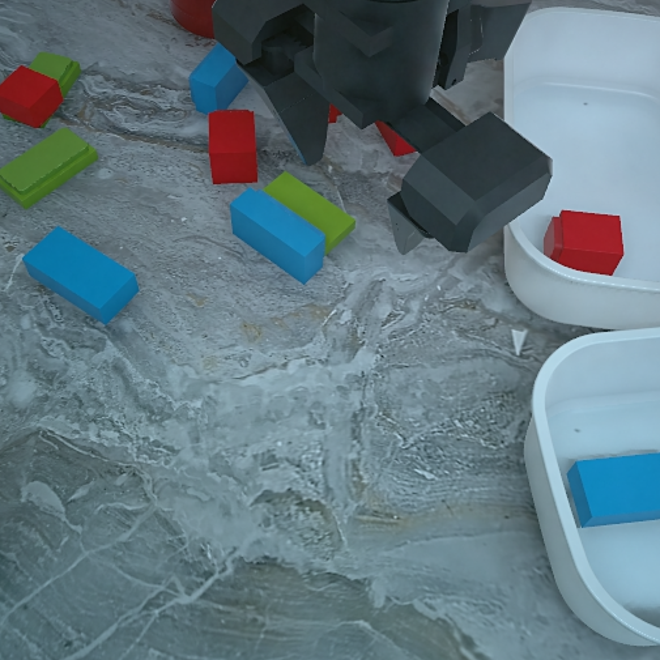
How far does the camera sit from the red block at column 234, row 152? No need to be exact. 0.55 m
The green toy brick at column 68, row 148 is how far from the camera? No need to be exact. 0.57 m
hey which is further back, the point at column 607, row 111 or the blue toy brick at column 250, row 222 The point at column 607, row 111
